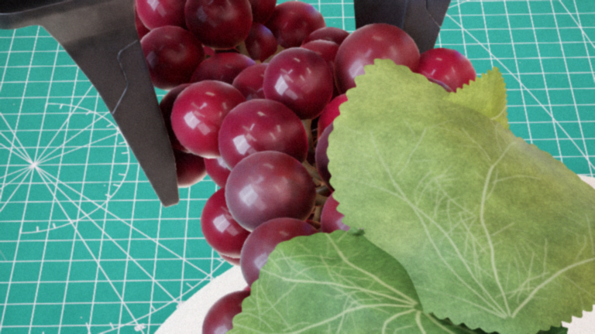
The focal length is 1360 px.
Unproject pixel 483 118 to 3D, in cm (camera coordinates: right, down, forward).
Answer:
(3.7, -1.0, 26.7)

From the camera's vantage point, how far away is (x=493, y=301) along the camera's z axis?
238mm

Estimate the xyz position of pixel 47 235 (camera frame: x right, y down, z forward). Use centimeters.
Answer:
(-9.0, 2.5, 48.8)

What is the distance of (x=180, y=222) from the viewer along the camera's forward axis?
492 millimetres

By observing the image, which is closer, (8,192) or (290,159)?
(290,159)

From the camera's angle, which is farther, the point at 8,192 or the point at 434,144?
the point at 8,192

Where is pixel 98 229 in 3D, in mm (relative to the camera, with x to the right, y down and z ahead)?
(-72, 23, 490)

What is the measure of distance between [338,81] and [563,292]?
0.268ft

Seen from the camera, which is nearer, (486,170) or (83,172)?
(486,170)

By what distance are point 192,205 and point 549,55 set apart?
0.544 feet

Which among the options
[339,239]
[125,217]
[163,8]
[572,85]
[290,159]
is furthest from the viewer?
[572,85]

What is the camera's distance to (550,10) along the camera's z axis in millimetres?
581

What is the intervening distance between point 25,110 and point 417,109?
0.307 m

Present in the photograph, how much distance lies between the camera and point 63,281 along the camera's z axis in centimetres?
47.2

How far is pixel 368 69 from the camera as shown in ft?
0.865

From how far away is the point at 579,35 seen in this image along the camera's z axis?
56.8 cm

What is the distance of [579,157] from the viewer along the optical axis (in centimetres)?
51.3

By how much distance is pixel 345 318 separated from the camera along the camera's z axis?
0.242 meters

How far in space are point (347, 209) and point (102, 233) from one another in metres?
0.247

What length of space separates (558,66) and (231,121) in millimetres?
294

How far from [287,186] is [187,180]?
63 millimetres

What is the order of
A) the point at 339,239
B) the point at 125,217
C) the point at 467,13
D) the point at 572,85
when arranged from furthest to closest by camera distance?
the point at 467,13 → the point at 572,85 → the point at 125,217 → the point at 339,239

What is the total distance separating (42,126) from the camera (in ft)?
1.745
